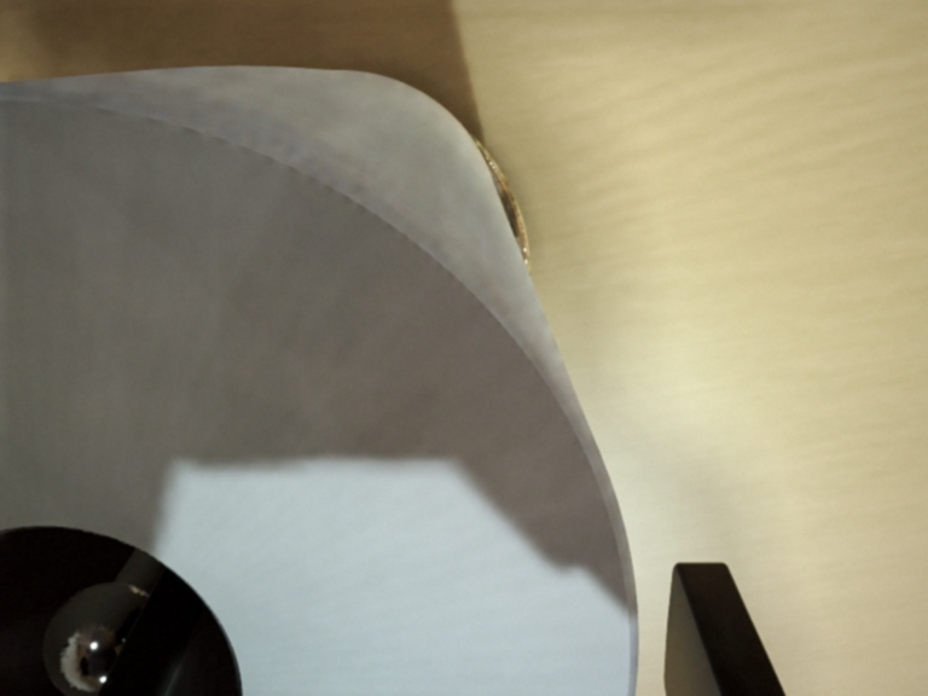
To point straight at the surface at x=330, y=132, the robot's hand shifts in its camera picture up.
Aligning the TCP with the surface at x=903, y=262 requires a shift to the right.
Only counting the approach direction, the surface at x=833, y=274 is forward of the fingertip plane by 26.4 centimeters.
The approach-axis offset between the TCP and the surface at x=330, y=132 is 0.7 centimeters.
